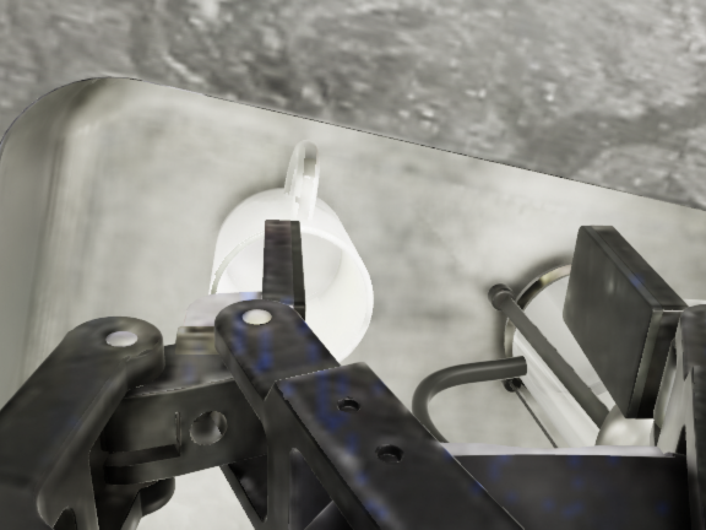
| the surface at (357, 48) z-depth | 12 inches |
| farther one between the surface at (304, 183) and the surface at (446, 185) | the surface at (446, 185) |
| the surface at (446, 185)–the surface at (357, 48) distance | 7 inches |
| the surface at (451, 106) observed depth | 13 inches |
| the surface at (103, 171) distance from lens | 18 inches |
| range to the surface at (497, 306) | 20 inches |
